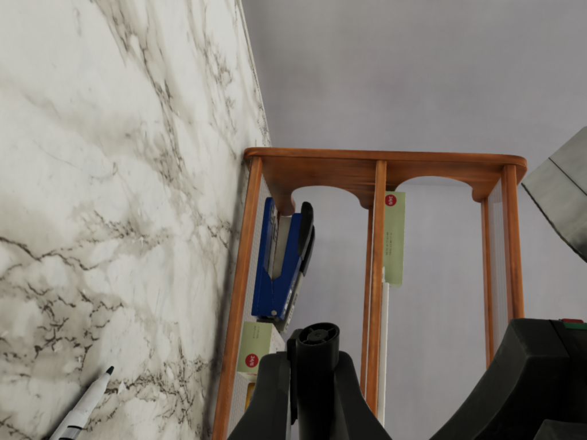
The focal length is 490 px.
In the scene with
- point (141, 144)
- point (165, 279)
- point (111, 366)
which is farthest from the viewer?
point (165, 279)

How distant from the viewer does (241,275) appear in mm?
507

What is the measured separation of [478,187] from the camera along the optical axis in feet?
1.87

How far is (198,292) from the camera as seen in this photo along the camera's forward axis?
437 millimetres

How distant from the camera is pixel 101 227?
0.27 m

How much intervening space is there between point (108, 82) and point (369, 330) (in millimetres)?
324

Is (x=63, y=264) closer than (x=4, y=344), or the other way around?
(x=4, y=344)

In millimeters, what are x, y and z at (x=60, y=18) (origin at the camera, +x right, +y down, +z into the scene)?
(-107, -93, 226)

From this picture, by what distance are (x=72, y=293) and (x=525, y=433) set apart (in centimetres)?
20.8

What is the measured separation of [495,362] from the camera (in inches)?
6.31

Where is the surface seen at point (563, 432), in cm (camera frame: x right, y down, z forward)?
(6.4, 5.0, 11.7)

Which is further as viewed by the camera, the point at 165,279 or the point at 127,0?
the point at 165,279

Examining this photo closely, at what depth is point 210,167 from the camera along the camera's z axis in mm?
454

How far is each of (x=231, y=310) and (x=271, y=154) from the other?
6.95 inches

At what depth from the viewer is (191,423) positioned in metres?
0.44

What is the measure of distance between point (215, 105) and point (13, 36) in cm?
26.7

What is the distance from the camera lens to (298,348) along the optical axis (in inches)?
5.28
